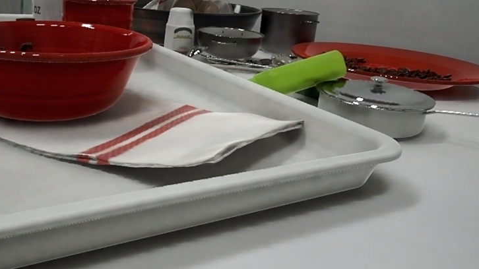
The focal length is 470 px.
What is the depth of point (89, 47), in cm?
44.0
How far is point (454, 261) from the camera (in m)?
0.23
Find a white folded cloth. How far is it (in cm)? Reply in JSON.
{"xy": [134, 134], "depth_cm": 32.7}
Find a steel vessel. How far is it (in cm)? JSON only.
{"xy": [220, 47], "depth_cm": 62.5}
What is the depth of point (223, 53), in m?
0.63
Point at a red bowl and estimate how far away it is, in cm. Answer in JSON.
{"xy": [107, 55], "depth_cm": 31.6}
